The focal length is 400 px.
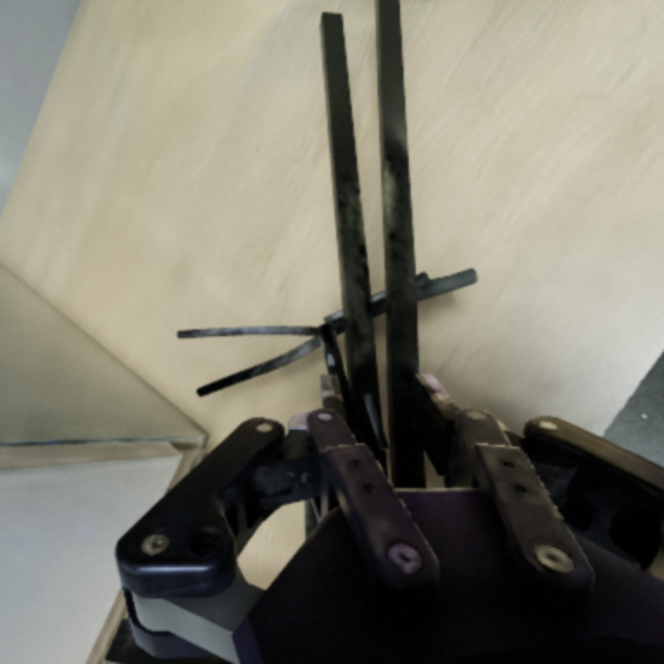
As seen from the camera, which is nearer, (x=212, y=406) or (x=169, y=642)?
(x=169, y=642)

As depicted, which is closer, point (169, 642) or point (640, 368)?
point (169, 642)

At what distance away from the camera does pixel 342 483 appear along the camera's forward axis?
86mm

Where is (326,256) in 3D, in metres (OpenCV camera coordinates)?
(-0.008, -0.046, 0.266)

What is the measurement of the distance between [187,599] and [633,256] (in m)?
0.221

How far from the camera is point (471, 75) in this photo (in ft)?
0.827

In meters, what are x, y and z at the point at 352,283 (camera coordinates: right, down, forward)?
(0.006, -0.019, 0.181)

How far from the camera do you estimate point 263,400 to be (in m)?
0.263

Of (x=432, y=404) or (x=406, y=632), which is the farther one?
(x=432, y=404)

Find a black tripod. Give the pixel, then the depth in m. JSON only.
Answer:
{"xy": [344, 150], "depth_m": 0.207}

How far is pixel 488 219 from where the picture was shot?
23.0 centimetres

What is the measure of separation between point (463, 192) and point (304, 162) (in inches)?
4.37

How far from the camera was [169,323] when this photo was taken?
31.4cm

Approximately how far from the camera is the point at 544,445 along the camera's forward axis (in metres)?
0.118

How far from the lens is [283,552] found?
0.234m

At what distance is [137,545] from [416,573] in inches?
2.06

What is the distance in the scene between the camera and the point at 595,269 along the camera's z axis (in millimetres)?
206

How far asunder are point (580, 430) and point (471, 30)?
9.39 inches
